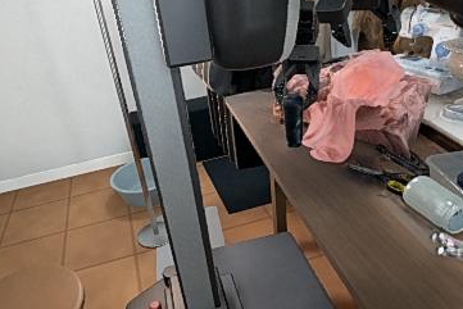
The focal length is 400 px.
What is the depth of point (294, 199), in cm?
87.4
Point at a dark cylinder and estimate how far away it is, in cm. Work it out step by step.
Pixel: (294, 101)
Opposite edges: (293, 91), (293, 147)
Apparent size = 147 - 91 = 56 px
Actual size: about 13.7 cm
Depth = focal length * actual size / apparent size = 400 * 13.7 / 56 = 97.9 cm
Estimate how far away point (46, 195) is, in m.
2.470
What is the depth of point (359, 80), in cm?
111.8
